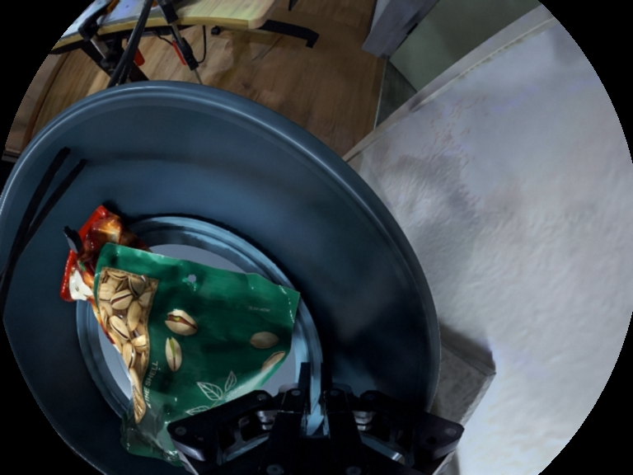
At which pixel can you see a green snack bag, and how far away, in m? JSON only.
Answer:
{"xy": [222, 344], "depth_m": 0.116}

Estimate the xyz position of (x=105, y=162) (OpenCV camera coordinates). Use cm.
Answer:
(-11.9, -4.2, 8.1)

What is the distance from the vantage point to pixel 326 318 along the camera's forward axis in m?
0.149

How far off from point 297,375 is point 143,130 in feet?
0.608

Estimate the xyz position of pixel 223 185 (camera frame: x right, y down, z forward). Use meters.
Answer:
(-0.051, -0.029, 0.114)

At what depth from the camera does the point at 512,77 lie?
148mm

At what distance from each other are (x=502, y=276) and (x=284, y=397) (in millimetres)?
215

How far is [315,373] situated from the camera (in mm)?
148

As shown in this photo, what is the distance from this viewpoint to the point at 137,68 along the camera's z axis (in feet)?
1.206

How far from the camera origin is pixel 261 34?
0.930 m

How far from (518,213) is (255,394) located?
0.261m

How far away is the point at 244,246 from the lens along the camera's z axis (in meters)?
0.147

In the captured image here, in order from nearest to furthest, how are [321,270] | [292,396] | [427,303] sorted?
[427,303]
[292,396]
[321,270]

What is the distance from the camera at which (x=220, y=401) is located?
3.97 inches

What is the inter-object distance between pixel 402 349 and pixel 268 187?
102 millimetres

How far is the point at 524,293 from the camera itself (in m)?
0.134

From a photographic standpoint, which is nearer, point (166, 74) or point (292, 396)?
point (292, 396)

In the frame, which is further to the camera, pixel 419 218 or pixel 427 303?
pixel 419 218
